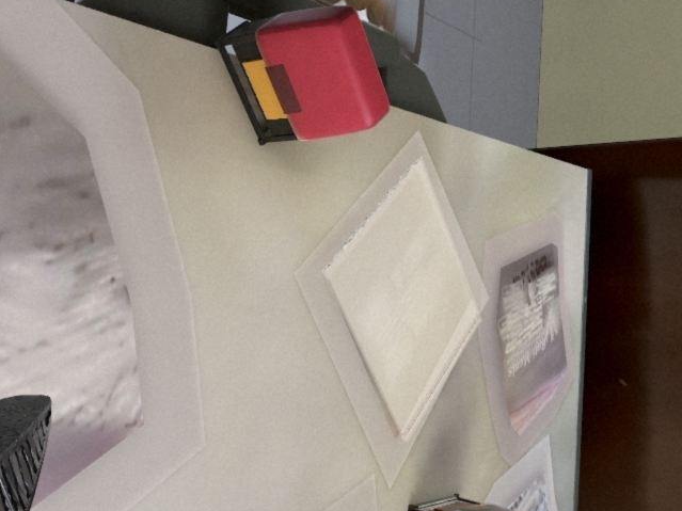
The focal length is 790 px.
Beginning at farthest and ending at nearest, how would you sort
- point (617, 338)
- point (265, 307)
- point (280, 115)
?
1. point (617, 338)
2. point (265, 307)
3. point (280, 115)

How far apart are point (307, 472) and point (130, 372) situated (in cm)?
17.7

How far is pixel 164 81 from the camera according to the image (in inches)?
17.21

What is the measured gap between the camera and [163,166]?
43.9 cm

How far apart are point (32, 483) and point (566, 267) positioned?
776 mm

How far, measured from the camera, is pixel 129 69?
0.419 metres

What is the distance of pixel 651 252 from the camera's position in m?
0.933

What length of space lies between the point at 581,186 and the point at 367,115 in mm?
526

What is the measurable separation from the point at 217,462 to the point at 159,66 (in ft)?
0.770

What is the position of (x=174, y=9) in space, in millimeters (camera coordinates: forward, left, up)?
(453, 96, 142)

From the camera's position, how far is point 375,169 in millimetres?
593

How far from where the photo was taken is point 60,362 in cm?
38.2

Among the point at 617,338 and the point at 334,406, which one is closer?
the point at 334,406

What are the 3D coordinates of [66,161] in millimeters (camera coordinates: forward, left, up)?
(382, 134, 46)

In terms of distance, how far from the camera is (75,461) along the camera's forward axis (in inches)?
15.47

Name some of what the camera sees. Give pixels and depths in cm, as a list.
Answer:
- red self-inking stamp [311,48]: 42.8 cm
- flat rectangular sheet [406,290]: 61.3 cm

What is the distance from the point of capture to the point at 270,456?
515 millimetres
